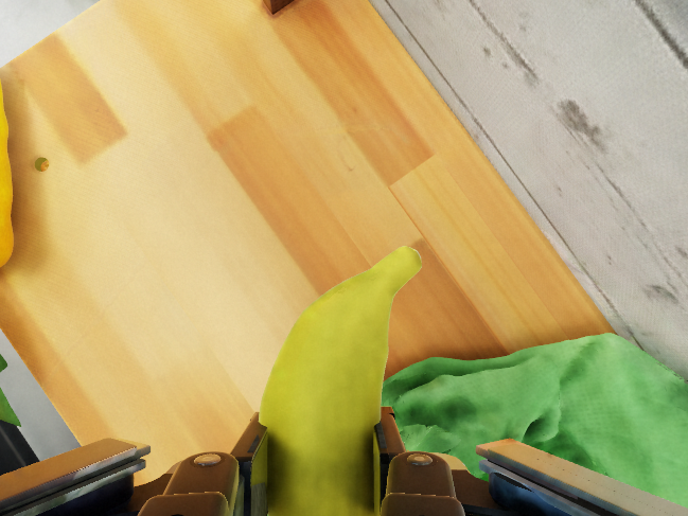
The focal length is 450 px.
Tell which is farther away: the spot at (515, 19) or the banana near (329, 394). the spot at (515, 19)
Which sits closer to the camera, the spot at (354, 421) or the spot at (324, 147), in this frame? the spot at (354, 421)
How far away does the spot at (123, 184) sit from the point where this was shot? 22.7 cm
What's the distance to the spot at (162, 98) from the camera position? 22.9 cm
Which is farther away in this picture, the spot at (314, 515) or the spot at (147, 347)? the spot at (147, 347)
